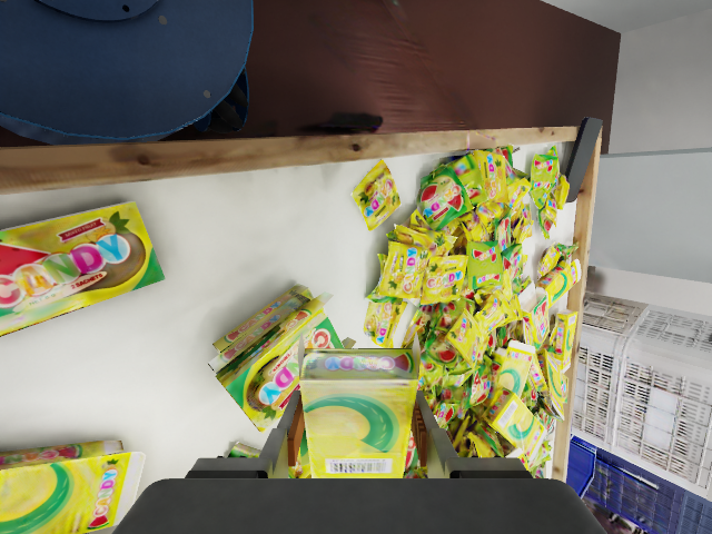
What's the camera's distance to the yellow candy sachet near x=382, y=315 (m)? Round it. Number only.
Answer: 0.41
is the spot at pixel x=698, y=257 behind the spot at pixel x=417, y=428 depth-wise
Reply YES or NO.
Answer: YES.
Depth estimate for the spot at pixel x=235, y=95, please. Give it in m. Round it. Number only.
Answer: 0.71
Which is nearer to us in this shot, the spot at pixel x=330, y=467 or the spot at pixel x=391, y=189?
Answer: spot at pixel x=330, y=467
